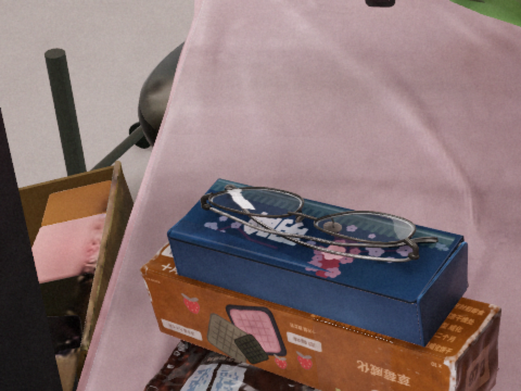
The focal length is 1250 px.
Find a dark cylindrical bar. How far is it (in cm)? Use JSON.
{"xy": [68, 120], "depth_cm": 196.5}
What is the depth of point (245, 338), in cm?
71.9
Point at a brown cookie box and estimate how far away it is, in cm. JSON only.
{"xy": [277, 330], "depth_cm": 70.0}
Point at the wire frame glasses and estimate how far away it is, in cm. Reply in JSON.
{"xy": [399, 231], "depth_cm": 65.5}
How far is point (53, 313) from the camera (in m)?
1.48
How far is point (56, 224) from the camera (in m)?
1.62
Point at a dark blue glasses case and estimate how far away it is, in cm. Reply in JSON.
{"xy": [414, 313], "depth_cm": 63.9}
